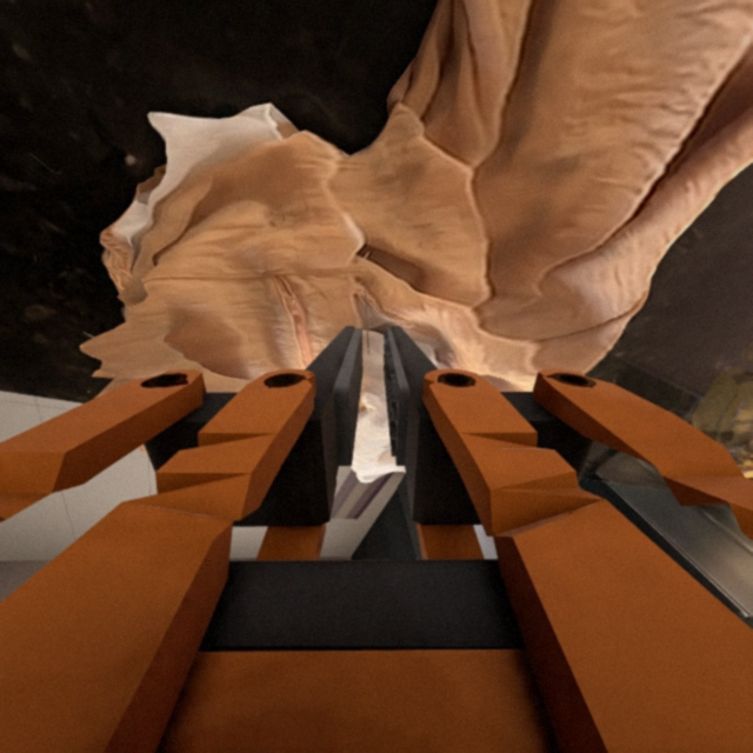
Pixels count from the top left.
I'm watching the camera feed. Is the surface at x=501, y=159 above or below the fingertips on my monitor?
above
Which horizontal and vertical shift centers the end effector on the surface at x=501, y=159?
6.1cm right / 8.2cm up
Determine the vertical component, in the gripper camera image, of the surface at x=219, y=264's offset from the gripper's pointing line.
3.6cm up
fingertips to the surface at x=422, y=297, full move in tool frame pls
2.4cm right / 2.1cm up / 2.0cm forward
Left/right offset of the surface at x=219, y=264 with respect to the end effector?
7.1cm left
